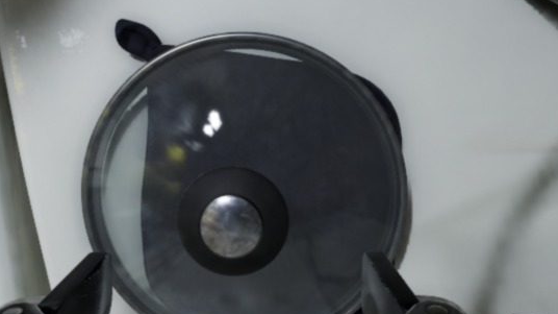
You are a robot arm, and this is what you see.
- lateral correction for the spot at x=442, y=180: Right.
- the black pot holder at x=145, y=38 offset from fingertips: 6.1 cm left, 9.4 cm up, 10.3 cm forward.
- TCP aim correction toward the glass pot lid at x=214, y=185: 1.4 cm left, 2.1 cm up.
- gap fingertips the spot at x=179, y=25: 15.9 cm.
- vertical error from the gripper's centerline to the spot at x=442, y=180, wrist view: 0.5 cm up.
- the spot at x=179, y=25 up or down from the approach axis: Up.
